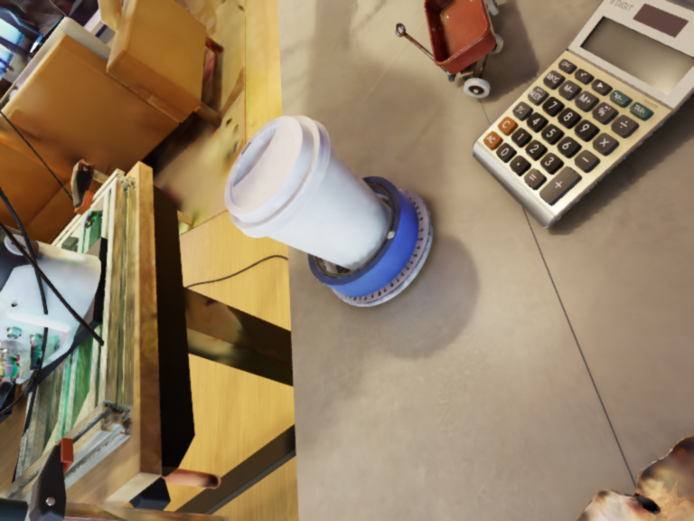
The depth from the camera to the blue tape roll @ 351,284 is 15.6 in.
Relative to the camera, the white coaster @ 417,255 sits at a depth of 15.5 in.
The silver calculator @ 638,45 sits 12.9 in from the camera.
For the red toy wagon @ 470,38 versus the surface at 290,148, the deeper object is the red toy wagon @ 470,38.
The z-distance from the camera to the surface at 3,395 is 27.9 in.
